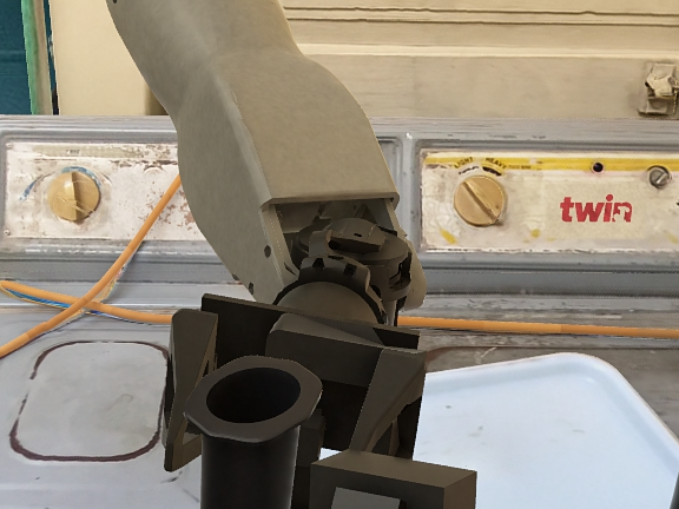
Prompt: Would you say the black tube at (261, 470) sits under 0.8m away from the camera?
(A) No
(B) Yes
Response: (B)

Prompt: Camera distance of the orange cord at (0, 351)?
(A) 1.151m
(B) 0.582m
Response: (A)

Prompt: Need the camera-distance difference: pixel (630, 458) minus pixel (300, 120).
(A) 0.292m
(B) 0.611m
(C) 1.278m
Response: (A)

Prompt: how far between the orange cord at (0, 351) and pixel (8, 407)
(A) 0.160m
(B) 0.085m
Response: (B)

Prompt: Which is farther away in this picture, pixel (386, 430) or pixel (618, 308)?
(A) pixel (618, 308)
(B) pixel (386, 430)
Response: (A)

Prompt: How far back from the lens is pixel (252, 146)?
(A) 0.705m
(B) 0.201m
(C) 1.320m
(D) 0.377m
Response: (A)

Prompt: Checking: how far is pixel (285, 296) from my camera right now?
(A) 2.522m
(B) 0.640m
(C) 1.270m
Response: (B)

